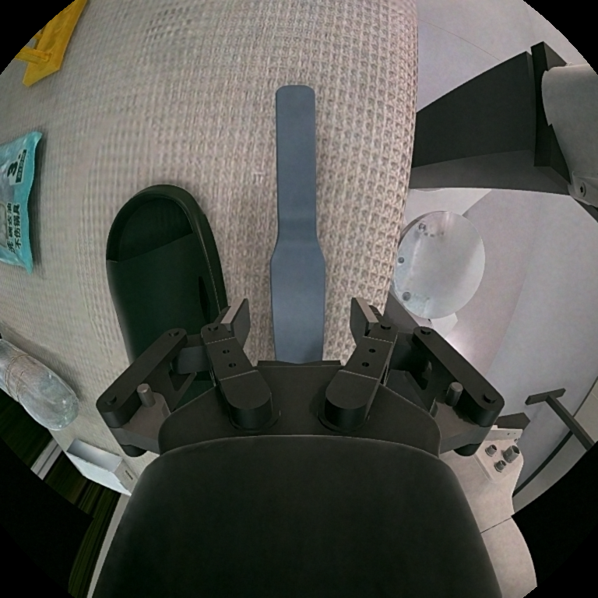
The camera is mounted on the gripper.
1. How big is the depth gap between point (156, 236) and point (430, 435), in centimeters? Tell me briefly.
Something like 12.8 centimetres.
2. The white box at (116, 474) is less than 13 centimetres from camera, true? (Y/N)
N
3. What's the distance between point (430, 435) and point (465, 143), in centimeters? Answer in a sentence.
I'd say 38.9 centimetres.
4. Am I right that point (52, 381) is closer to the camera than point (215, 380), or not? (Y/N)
N
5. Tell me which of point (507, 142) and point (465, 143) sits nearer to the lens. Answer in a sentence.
I'd say point (507, 142).
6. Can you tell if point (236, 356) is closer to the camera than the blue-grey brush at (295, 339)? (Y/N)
Y
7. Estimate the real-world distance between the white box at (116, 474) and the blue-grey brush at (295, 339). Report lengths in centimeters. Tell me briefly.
approx 43.3 centimetres
